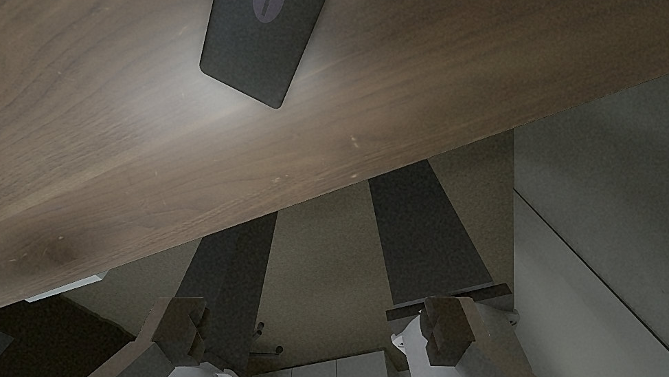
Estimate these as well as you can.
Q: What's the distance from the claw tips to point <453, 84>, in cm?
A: 21.5
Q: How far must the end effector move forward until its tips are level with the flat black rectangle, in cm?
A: 18.2
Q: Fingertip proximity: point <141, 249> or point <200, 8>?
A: point <200, 8>
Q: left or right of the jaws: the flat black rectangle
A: left
